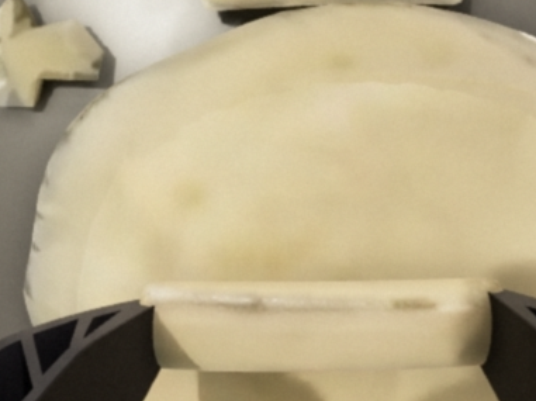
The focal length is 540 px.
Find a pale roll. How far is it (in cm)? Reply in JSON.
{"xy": [204, 344], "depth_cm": 10.9}
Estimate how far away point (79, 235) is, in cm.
15.1
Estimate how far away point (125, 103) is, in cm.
14.8
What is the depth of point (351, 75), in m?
0.139
